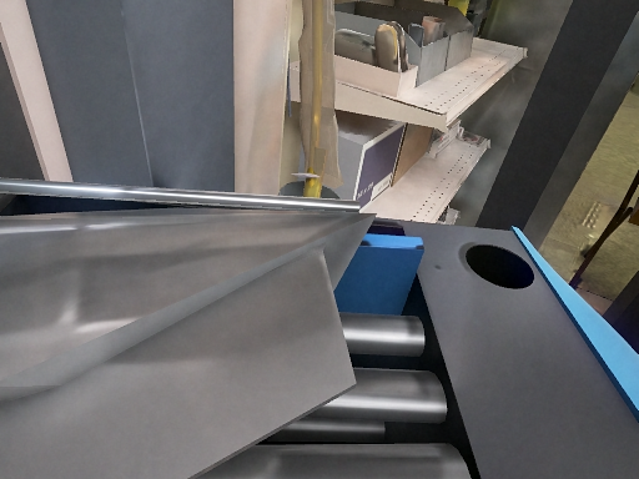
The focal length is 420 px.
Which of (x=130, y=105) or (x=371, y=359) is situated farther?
(x=371, y=359)

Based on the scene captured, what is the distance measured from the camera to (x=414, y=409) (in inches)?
15.32

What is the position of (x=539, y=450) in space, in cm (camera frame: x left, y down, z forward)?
(-18.3, 17.5, 34.6)

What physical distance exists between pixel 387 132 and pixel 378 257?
669 millimetres

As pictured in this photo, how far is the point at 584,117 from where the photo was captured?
1519 millimetres

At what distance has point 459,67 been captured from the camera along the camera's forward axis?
1.145 metres

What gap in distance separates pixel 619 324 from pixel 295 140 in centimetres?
116.1

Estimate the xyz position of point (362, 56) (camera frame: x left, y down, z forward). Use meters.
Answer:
(-0.091, -0.386, 0.881)

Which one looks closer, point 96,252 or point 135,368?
point 135,368

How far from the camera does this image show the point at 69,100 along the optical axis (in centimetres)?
58.9

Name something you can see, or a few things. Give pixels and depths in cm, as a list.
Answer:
- brown carton (416, 144): 133.8 cm

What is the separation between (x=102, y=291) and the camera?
24.6 cm

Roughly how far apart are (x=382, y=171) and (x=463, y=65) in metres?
0.377

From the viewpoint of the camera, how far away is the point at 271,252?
0.972ft

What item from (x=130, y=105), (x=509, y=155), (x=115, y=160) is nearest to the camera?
(x=130, y=105)

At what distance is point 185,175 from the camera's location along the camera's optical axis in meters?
0.700

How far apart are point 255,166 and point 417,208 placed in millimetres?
518

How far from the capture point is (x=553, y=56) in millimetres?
1084
